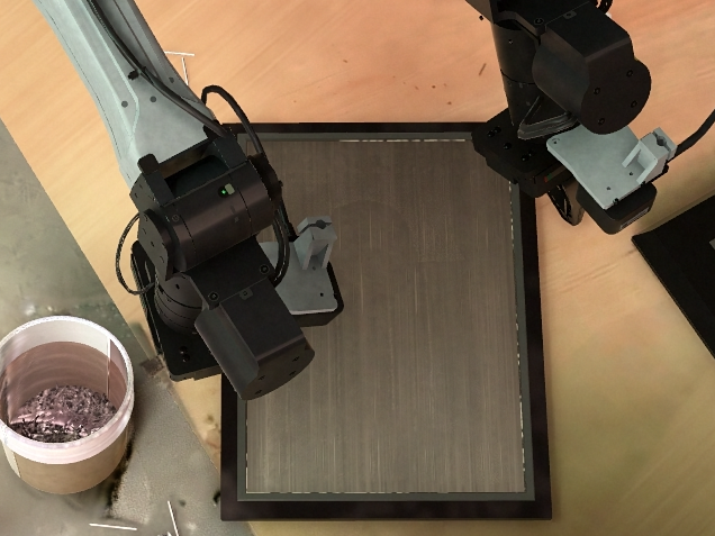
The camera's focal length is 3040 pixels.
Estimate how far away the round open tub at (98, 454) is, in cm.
213.0
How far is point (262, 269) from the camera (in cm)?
194.1
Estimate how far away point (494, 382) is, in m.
2.13
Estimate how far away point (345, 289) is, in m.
2.17
